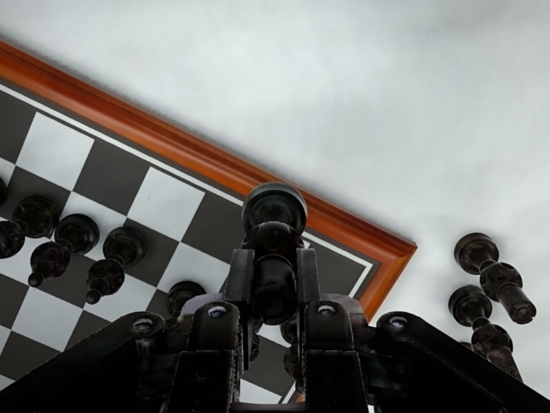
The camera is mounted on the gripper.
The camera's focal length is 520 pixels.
> Determine if the end effector, advanced 2 in along its pointing direction, would still be short of the black pawn at (5,242). Answer in JSON.
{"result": true}
> Does the black pawn at (5,242) appear on the left or right relative to the tool tip? Answer in JSON.
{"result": "left"}
